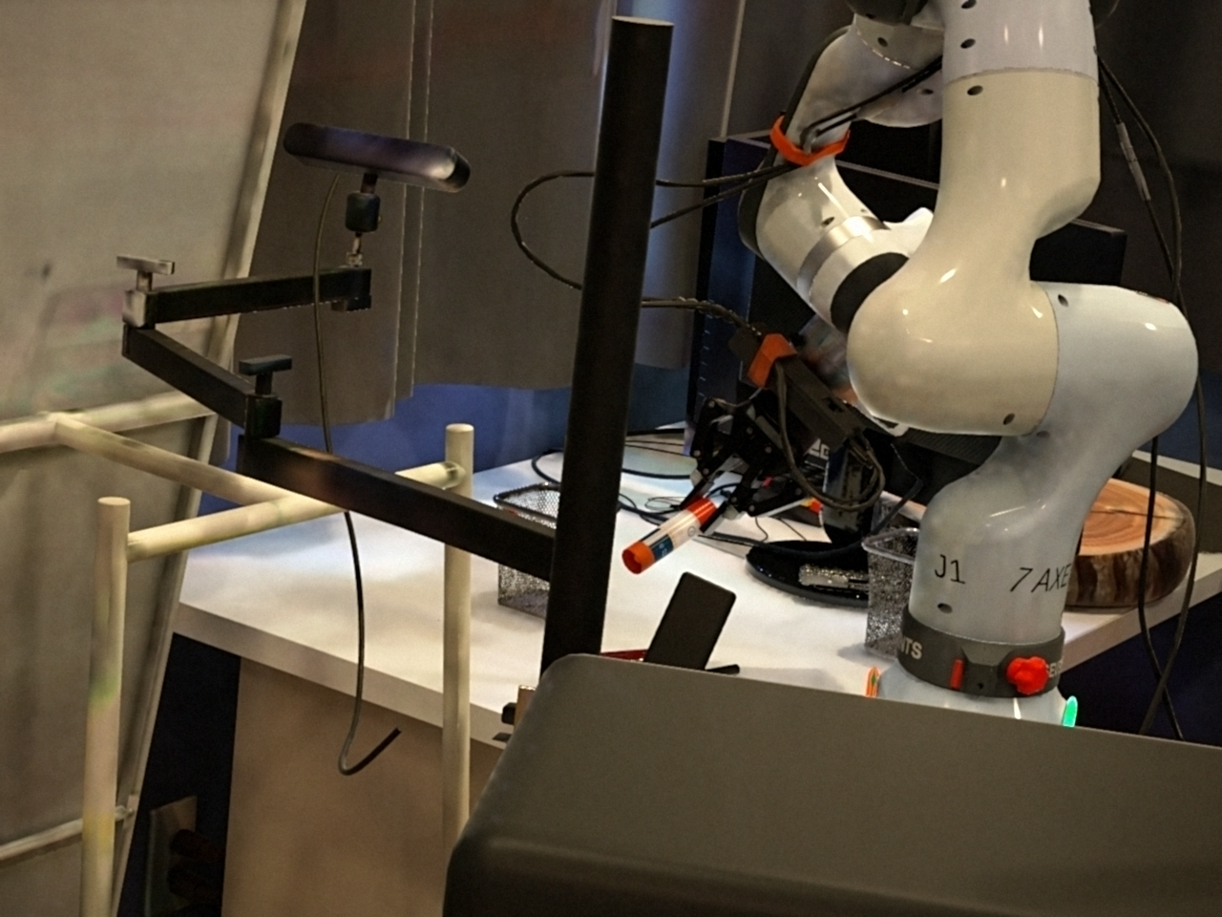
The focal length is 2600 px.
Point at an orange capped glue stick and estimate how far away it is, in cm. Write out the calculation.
Location: (632, 556)
Opposite edges: (625, 566), (696, 518)
Span in pixels = √((696 − 625)² + (566 − 518)²) = 86 px
Physical span ≈ 8.1 cm
Distance from the camera = focal length × physical span ÷ span in pixels = 2600 × 8.1 ÷ 86 = 244.9 cm
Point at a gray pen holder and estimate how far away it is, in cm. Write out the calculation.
Location: (873, 644)
Opposite edges: (874, 653), (892, 527)
Span in pixels = √((892 − 874)² + (653 − 527)²) = 127 px
Physical span ≈ 12.5 cm
Distance from the camera = focal length × physical span ÷ span in pixels = 2600 × 12.5 ÷ 127 = 255.9 cm
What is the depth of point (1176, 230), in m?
1.969
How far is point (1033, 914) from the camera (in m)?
1.289
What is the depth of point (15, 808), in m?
2.190
